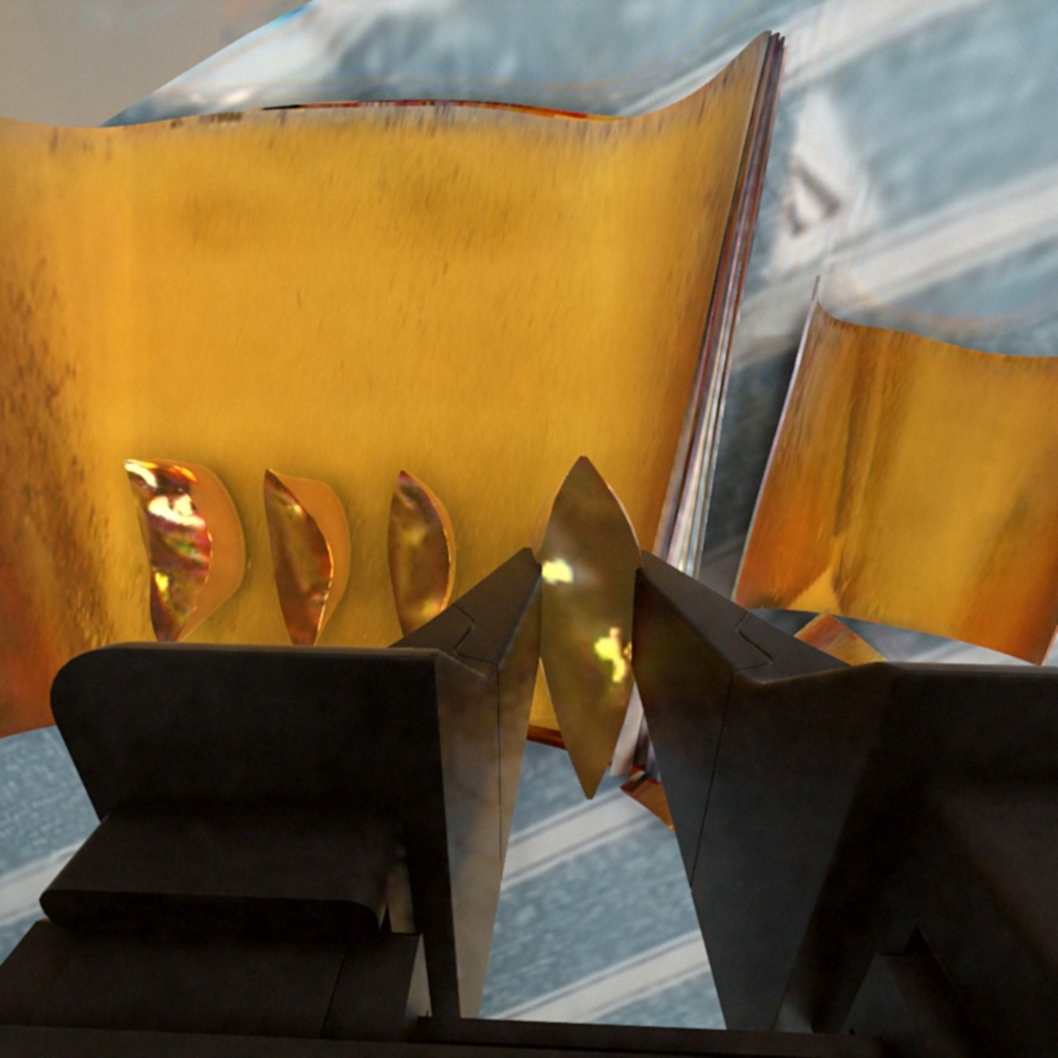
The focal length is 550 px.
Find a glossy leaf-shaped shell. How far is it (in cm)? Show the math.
Pixel: (573, 595)
Opposite edges: (541, 632), (632, 622)
Span in pixels = √((632 - 541)² + (632 - 622)²) = 92 px
True span ≈ 1.7 cm
Distance = focal length × true span / span in pixels = 550 × 1.7 / 92 = 10.2 cm
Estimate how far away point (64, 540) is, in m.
0.201
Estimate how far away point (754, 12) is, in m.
0.185
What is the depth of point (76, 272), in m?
0.188
